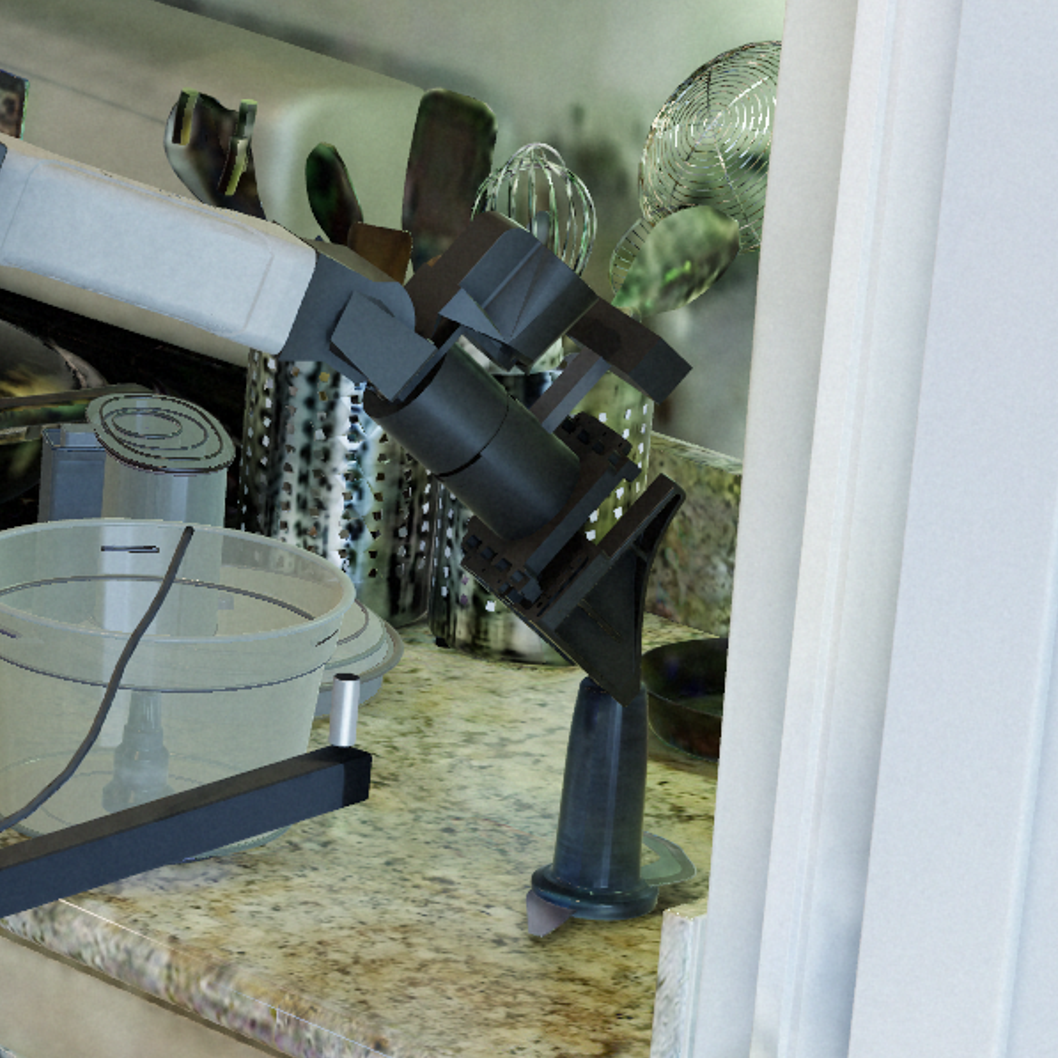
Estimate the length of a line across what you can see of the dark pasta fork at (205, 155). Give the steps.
True size: about 5.0 cm
Edges: (166, 158), (251, 152)
Apparent size = sqrt((251 - 166)^2 + (158 - 152)^2) = 85 px
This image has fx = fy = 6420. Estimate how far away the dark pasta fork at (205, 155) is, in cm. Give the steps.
Depth = focal length * true size / apparent size = 6420 * 5.0 / 85 = 377.6 cm
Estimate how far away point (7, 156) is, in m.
3.063
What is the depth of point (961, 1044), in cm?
287.3
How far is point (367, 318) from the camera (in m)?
3.150
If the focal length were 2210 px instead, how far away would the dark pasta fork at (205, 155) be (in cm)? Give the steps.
Depth = focal length * true size / apparent size = 2210 * 5.0 / 85 = 130.0 cm
